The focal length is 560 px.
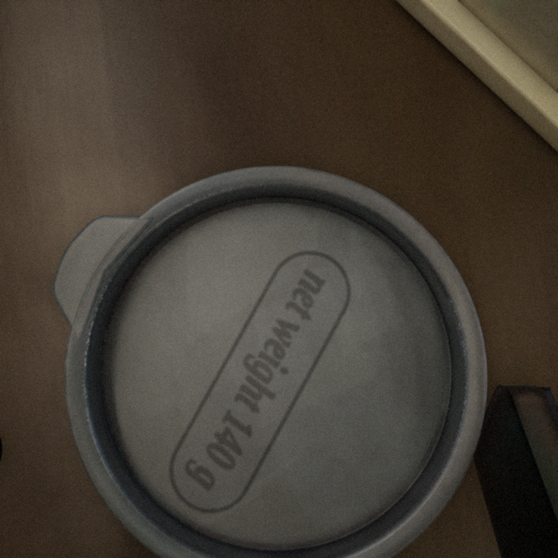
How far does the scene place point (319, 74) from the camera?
0.486ft

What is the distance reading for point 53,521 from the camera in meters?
0.14

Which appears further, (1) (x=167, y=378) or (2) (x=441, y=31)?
(2) (x=441, y=31)

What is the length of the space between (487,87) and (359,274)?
8.3 centimetres

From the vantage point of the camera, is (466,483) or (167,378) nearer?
(167,378)

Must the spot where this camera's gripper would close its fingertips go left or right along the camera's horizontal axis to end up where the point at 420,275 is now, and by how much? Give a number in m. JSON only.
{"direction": "right", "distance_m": 0.032}

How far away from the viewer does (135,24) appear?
150mm

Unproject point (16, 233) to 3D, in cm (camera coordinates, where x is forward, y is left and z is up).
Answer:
(14.6, 6.9, 1.2)

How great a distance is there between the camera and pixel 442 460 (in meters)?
0.09

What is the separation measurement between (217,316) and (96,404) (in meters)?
0.02

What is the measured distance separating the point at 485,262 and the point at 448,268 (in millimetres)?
62

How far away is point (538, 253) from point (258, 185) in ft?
0.29

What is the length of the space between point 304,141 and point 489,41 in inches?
2.01

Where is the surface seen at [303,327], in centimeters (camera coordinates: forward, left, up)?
(9.4, -0.4, -0.8)

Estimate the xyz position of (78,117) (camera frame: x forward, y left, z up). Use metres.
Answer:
(0.148, 0.053, 0.043)

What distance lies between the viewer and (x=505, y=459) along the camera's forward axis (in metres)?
0.09

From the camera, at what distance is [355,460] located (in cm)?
9.2

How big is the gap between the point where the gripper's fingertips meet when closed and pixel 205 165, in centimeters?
6.2

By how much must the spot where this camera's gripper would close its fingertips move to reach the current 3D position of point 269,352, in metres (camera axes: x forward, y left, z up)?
(-0.012, -0.006, 0.002)

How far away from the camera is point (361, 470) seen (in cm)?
9.2

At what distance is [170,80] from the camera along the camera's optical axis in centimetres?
14.9

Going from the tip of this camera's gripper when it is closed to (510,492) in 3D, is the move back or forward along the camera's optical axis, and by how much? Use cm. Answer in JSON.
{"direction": "back", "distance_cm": 2.0}

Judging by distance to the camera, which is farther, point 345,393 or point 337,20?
point 337,20

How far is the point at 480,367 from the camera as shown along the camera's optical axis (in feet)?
0.28

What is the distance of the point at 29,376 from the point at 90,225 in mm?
72
